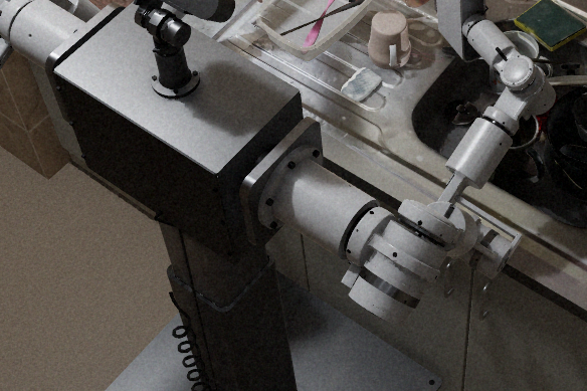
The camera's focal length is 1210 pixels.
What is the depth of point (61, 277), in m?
3.062
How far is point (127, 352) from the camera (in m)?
2.935
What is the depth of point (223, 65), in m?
1.684
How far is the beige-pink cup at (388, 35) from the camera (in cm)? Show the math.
Real size ≈ 11.3 cm
Endpoints: (388, 10), (388, 69)
Size in pixels = 69 - 10 = 59 px
Distance = focal length · real size / size in pixels = 1210 · 11.3 / 59 = 231.7 cm
